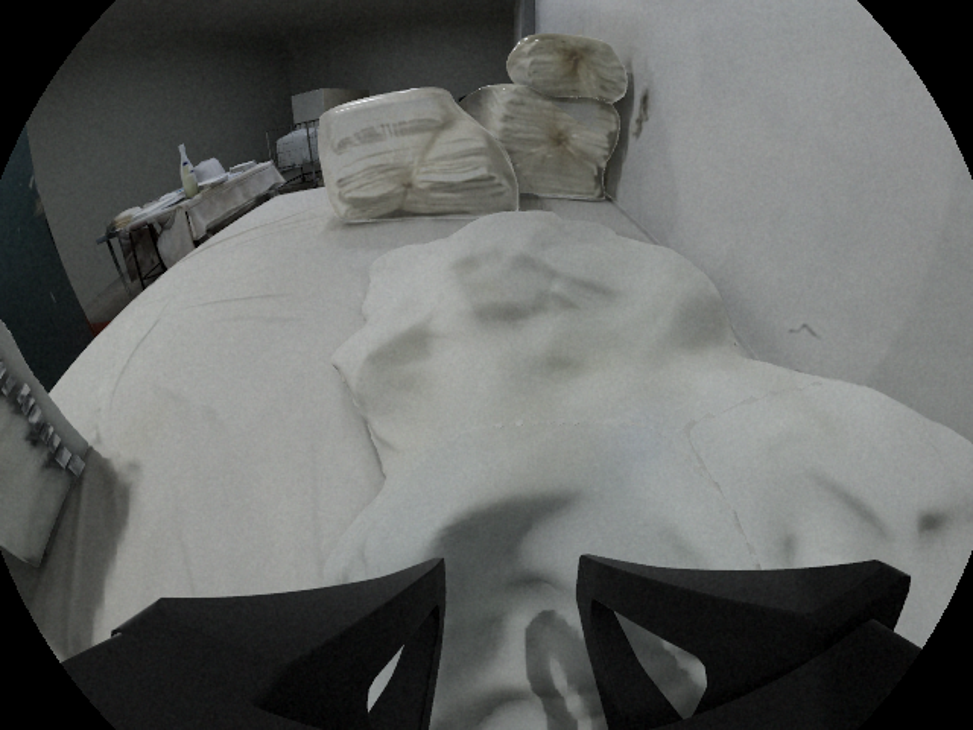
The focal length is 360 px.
In the end effector's own frame, reaching pixel 686,441 takes a move of 10.1 centimetres right, 1.9 centimetres up and 8.4 centimetres forward.
Depth-wise, along the approach, pixel 441,505 lies in front of the fingers by 3.2 centimetres.
Compared with the fingertips, pixel 441,505 sits off to the side by 2.2 centimetres left.
The horizontal offset in the image from the tool tip to pixel 529,420 is 2.1 centimetres right.
Projected onto the approach axis, the distance from the fingertips to pixel 529,420 comes to 14.0 centimetres.
Per the wrist feed, pointing the jaws at pixel 441,505 needs a move up.
